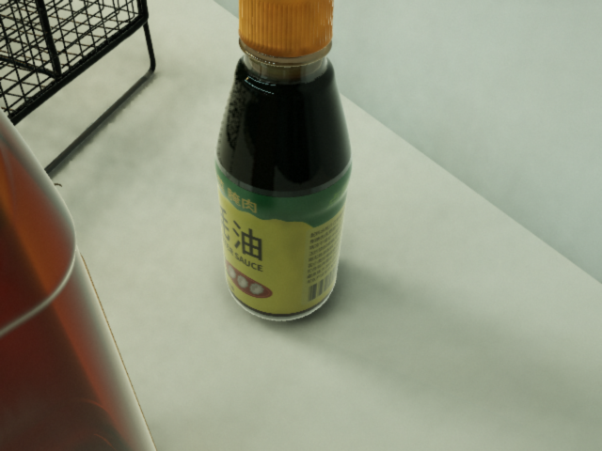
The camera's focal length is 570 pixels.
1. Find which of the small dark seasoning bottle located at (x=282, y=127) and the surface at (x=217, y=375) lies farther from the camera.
surface at (x=217, y=375)
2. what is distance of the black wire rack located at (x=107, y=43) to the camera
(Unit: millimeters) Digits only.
357
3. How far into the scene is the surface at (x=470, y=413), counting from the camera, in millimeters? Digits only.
243
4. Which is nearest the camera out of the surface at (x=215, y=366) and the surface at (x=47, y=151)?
surface at (x=215, y=366)
